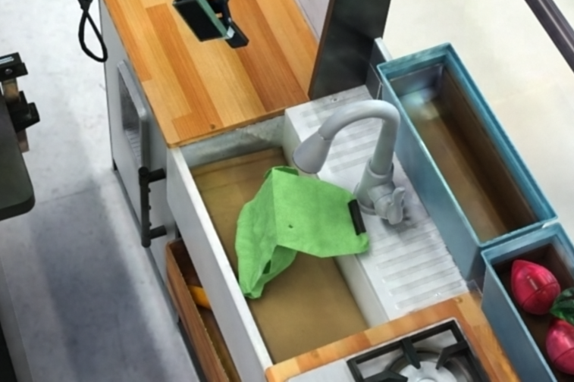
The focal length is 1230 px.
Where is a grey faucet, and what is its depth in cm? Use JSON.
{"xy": [305, 154], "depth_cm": 138.7}
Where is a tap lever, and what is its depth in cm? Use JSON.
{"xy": [393, 203], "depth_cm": 145.3}
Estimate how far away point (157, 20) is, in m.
1.68
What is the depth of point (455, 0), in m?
2.50
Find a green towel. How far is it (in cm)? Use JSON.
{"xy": [282, 204], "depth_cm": 148.9}
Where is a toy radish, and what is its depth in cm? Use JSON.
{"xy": [525, 283], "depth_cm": 130.4}
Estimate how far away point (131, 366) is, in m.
1.98
